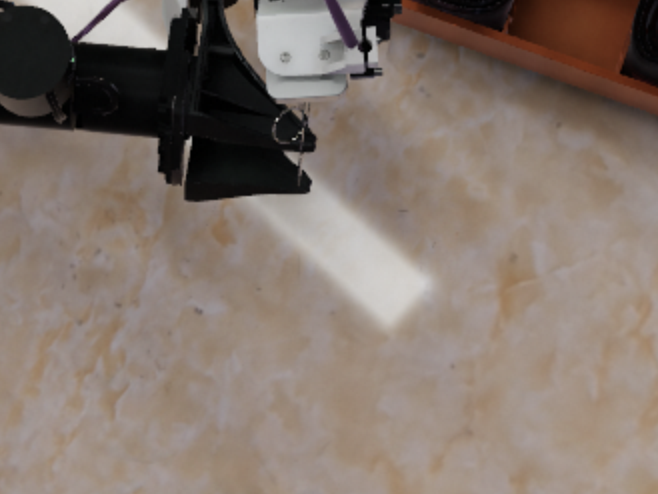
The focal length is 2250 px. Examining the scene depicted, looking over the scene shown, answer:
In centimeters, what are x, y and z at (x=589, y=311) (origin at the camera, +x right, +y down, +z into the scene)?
(18.1, 4.4, 156.9)

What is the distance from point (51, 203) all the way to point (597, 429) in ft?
1.349

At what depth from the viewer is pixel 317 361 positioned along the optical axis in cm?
156.4

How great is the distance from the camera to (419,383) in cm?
156.1

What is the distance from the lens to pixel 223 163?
1425 millimetres

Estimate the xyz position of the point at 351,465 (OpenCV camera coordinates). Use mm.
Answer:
(15, 149, 1552)

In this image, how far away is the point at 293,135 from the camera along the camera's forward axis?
1387 millimetres

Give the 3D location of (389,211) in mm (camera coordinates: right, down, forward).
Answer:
(42, -25, 1581)

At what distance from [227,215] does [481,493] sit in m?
0.261

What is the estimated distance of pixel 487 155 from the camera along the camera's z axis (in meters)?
1.587

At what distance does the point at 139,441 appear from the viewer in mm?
1556

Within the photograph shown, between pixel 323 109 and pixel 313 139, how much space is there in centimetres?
21.2

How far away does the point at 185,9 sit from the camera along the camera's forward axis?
4.665ft

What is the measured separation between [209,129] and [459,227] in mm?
270

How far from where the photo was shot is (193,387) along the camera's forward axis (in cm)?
156.1

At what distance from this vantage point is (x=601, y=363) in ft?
5.127
